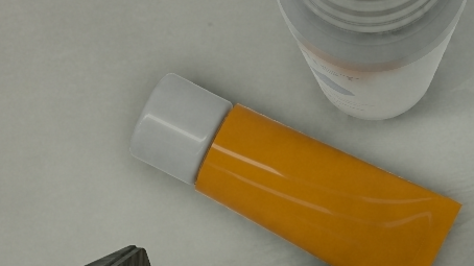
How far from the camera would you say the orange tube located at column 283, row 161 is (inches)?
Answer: About 10.5 inches from the camera.
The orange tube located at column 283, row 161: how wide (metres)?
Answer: Roughly 0.038 metres.
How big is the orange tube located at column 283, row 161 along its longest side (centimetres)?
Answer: Roughly 9.0 centimetres at its longest.
